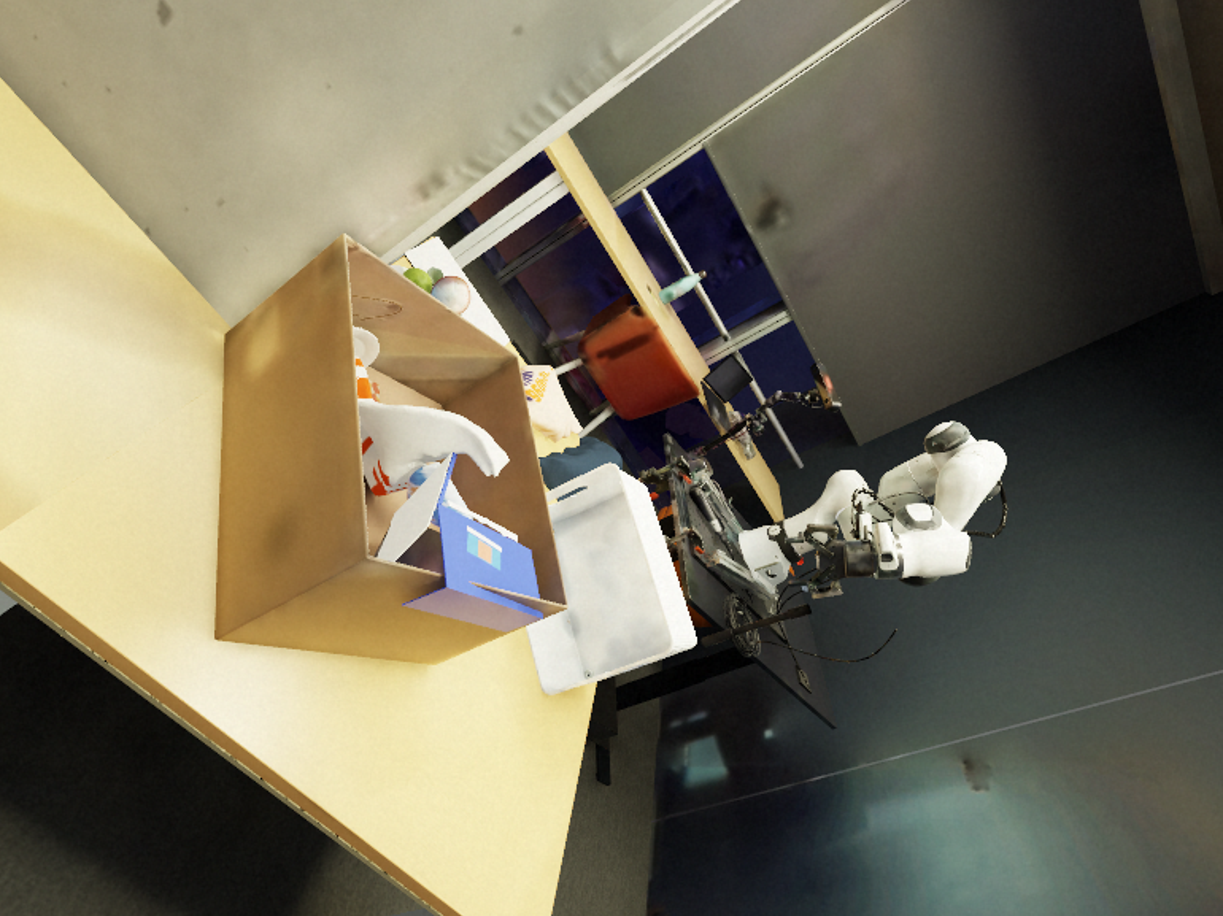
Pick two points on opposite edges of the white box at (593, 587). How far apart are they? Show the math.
True size ≈ 40.9 cm
Edge pixels: (560, 485), (622, 673)
Apparent size = sqrt((622 - 560)^2 + (673 - 485)^2) = 198 px
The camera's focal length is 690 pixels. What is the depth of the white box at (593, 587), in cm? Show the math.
Depth = focal length * true size / apparent size = 690 * 40.9 / 198 = 142.5 cm
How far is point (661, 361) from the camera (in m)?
3.227
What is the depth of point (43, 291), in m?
0.811
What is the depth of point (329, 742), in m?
0.892
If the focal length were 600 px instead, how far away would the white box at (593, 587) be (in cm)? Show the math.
Depth = focal length * true size / apparent size = 600 * 40.9 / 198 = 123.9 cm
